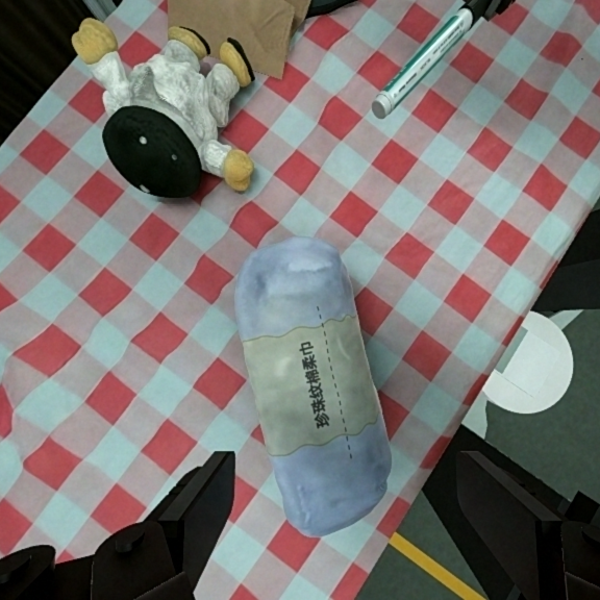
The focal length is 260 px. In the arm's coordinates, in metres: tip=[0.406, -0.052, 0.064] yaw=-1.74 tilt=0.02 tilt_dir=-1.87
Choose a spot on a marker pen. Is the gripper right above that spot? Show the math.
Marker pen: pixel (400, 81)
Where the gripper would land: (333, 408)
Offset right in the image ≈ 0.049 m
Offset up in the image ≈ 0.234 m
Image right, in the arm's axes = (cos(yaw), sin(yaw)) = (cos(-1.74), sin(-1.74)) = (-0.168, -0.986)
Image up, in the arm's axes = (-sin(yaw), cos(yaw)) = (0.986, -0.168)
Move = offset right * image right + offset up * image up = 0.049 * (-0.168, -0.986) + 0.234 * (0.986, -0.168) = (0.222, -0.088) m
Target = tip + move = (0.406, -0.052) + (0.222, -0.088) = (0.628, -0.140) m
Distance to move = sqrt(0.222^2 + (-0.088)^2) = 0.239 m
Lined up (within 0.02 m)? 0.239 >= 0.02, so no
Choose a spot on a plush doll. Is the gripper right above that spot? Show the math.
Plush doll: pixel (178, 139)
Where the gripper would land: (333, 408)
Offset right in the image ≈ -0.141 m
Offset up in the image ≈ 0.230 m
Image right, in the arm's axes = (cos(yaw), sin(yaw)) = (cos(-1.74), sin(-1.74)) = (-0.168, -0.986)
Image up, in the arm's axes = (-sin(yaw), cos(yaw)) = (0.986, -0.168)
Move = offset right * image right + offset up * image up = -0.141 * (-0.168, -0.986) + 0.230 * (0.986, -0.168) = (0.250, 0.100) m
Target = tip + move = (0.406, -0.052) + (0.250, 0.100) = (0.656, 0.048) m
Distance to move = sqrt(0.250^2 + 0.100^2) = 0.269 m
Lined up (within 0.02 m)? 0.269 >= 0.02, so no
